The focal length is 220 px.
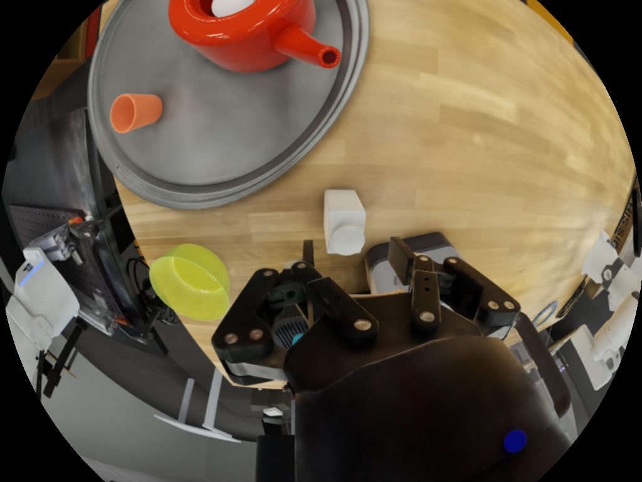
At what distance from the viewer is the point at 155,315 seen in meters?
0.384

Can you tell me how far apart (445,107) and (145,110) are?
30.3cm

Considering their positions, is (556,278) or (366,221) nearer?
(366,221)

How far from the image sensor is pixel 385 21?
135 mm

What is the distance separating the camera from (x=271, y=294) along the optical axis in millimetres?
115

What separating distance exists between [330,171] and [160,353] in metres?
0.611

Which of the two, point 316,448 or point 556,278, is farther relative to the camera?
point 556,278

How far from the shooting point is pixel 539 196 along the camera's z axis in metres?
0.243

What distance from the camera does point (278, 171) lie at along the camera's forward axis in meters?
0.209

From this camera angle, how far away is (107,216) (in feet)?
0.732

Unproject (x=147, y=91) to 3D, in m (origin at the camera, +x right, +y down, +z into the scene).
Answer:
(-0.189, -0.162, 0.151)

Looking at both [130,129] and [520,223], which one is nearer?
[130,129]

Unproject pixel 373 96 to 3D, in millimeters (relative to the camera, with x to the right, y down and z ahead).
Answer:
(52, -140, 182)

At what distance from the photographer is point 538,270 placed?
347 millimetres

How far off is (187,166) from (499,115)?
0.376 metres

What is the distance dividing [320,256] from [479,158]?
0.243 m

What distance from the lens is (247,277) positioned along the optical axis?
0.988 ft
